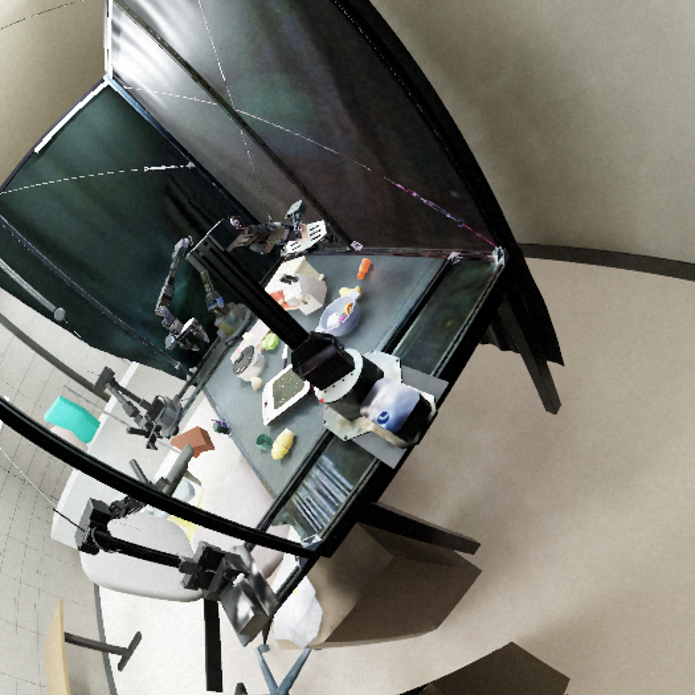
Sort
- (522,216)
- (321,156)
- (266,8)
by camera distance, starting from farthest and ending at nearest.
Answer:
(522,216), (321,156), (266,8)

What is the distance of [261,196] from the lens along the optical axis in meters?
1.313

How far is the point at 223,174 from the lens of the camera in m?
1.327

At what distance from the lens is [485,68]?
3.090ft

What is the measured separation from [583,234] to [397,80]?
1304mm

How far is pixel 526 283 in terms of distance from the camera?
789 mm

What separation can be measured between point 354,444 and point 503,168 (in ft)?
4.436

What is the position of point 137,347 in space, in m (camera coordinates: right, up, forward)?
(-0.956, 0.003, 1.414)

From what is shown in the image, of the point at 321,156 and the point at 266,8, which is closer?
the point at 266,8

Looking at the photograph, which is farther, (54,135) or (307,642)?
(54,135)

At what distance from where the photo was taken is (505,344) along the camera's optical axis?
1.157 meters

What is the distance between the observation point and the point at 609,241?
122.4 centimetres

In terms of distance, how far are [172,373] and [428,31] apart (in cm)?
181.3

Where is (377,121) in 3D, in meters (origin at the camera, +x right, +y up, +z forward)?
(0.055, 0.465, 0.623)

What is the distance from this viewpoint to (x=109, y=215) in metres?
1.211

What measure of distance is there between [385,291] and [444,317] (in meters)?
0.243

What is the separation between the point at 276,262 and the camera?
168.0cm
